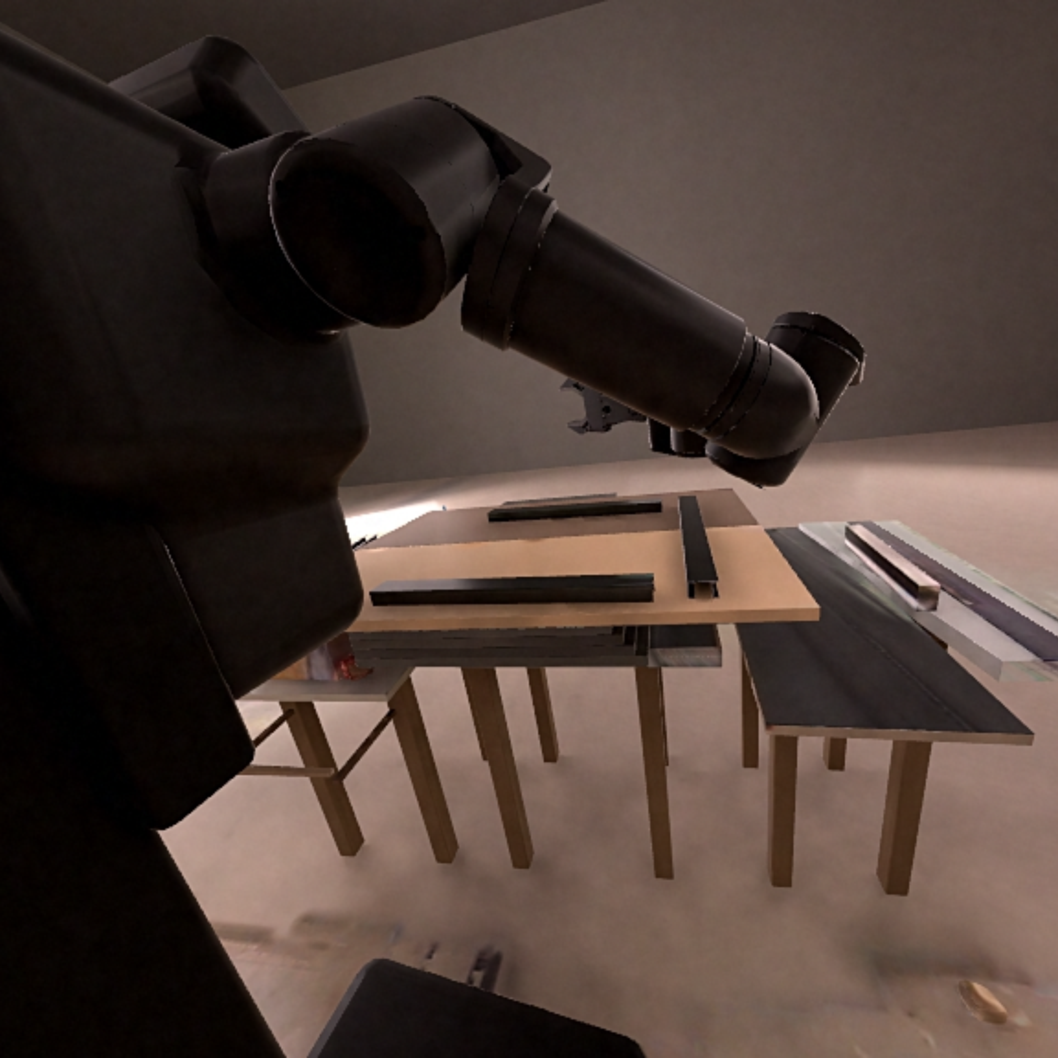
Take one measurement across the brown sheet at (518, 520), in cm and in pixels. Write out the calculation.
True size: about 81.2 cm
Opposite edges: (396, 528), (745, 506)
Size in pixels = sqrt((745 - 396)^2 + (528 - 506)^2) = 350 px
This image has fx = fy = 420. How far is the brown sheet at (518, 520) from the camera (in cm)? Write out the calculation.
Depth = focal length * true size / size in pixels = 420 * 81.2 / 350 = 97.4 cm
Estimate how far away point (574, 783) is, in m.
1.40
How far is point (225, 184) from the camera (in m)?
0.23
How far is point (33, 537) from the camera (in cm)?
19.7
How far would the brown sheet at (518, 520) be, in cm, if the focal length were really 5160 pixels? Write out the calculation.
Depth = focal length * true size / size in pixels = 5160 * 81.2 / 350 = 1197.1 cm
